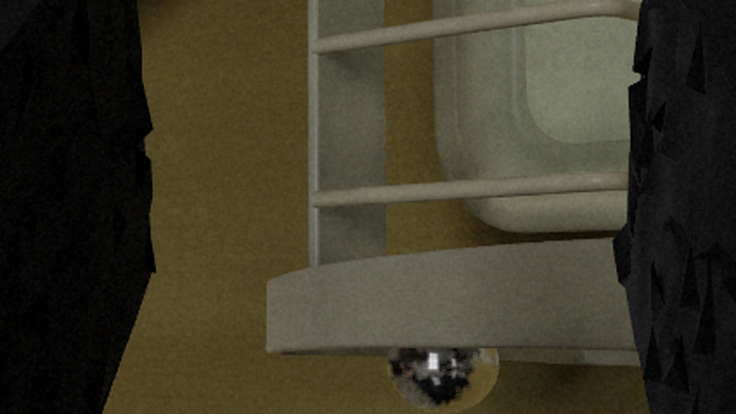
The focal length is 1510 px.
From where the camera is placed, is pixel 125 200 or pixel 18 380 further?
pixel 125 200

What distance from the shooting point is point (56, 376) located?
2.76 inches

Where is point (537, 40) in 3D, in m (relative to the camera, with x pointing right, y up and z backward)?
(0.037, 0.036, -0.327)

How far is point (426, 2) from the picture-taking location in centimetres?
35.5

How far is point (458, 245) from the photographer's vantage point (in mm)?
346

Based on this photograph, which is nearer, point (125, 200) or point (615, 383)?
point (125, 200)

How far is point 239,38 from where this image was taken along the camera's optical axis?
0.396 meters

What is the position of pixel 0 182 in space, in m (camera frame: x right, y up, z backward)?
(-0.015, 0.001, -0.062)

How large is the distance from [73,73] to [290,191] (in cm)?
30.7

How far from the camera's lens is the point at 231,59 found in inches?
15.67

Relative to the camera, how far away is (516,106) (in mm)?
330

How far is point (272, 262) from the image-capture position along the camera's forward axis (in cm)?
38.5

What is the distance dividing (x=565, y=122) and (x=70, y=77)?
255 millimetres

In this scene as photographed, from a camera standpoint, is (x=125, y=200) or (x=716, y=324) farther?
(x=125, y=200)

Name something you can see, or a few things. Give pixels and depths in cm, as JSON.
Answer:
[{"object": "white dish rack", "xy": [444, 304], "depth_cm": 18.3}]

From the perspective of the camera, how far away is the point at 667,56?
0.263 feet

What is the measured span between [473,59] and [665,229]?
0.254 metres

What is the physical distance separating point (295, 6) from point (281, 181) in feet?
0.146
